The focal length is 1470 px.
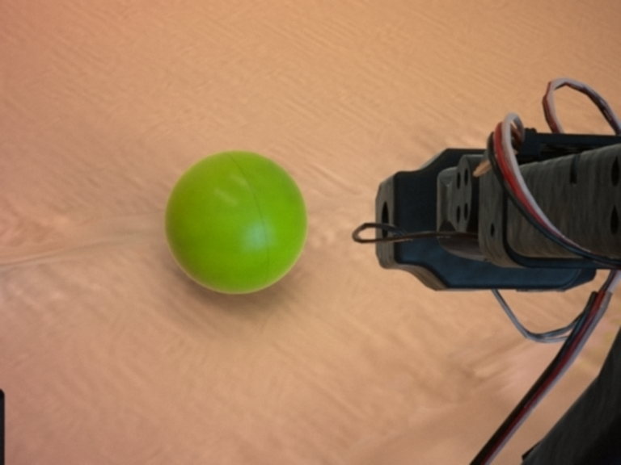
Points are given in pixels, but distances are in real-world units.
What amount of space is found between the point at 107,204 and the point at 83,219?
0.051 ft

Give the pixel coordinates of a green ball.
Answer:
[242,211]

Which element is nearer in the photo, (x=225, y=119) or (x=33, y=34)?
(x=225, y=119)

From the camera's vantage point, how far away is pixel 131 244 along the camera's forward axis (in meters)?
0.66

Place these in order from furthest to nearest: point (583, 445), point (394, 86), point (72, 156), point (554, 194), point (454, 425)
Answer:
point (394, 86)
point (72, 156)
point (454, 425)
point (554, 194)
point (583, 445)

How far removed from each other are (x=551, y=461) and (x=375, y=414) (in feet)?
0.92

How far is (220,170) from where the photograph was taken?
61.1 centimetres

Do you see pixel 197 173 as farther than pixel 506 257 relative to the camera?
Yes

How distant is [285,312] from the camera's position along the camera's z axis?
63.6 cm

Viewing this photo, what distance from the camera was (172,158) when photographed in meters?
0.72

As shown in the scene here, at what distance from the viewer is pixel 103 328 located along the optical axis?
24.32 inches

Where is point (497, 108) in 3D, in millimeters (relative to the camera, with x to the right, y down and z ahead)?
(100, -66, 780)

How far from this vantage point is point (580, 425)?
305 millimetres

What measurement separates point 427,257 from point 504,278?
0.03 meters

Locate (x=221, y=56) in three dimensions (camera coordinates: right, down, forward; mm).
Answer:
(-49, -95, 796)

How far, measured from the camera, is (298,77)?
0.79 meters

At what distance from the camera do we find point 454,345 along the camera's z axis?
2.065ft

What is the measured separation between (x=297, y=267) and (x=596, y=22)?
11.86 inches
